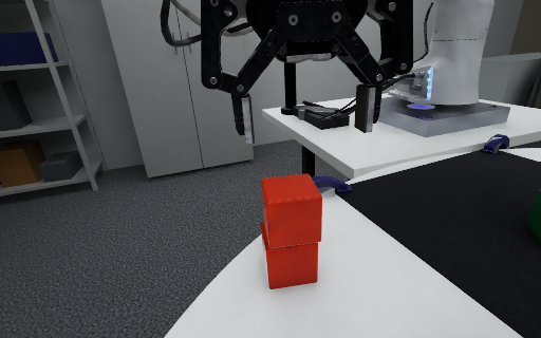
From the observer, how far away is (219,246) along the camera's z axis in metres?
1.524

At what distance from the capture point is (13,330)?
1130mm

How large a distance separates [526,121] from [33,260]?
2165mm

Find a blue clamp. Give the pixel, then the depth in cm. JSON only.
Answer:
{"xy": [492, 143], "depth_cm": 54.0}

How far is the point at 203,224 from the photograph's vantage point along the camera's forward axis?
172.3 cm

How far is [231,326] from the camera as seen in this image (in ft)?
0.793

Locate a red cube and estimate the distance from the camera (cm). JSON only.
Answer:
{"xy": [295, 222], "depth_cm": 24.6}

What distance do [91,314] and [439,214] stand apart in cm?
137.5

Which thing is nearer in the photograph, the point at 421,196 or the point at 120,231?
the point at 421,196

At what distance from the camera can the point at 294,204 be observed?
238mm

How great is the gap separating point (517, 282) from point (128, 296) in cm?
139.0

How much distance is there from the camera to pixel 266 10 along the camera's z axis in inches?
7.26

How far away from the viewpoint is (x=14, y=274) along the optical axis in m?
1.423

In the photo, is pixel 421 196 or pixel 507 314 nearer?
pixel 507 314

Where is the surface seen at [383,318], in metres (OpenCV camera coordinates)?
(0.096, 0.128, 0.241)

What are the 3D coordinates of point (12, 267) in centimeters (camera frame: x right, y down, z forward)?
(-134.7, 51.5, 146.8)

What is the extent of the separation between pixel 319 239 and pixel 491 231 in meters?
0.229

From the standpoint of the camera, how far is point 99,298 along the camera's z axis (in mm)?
1250

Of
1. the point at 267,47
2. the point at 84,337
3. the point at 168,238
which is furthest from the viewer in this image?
the point at 168,238
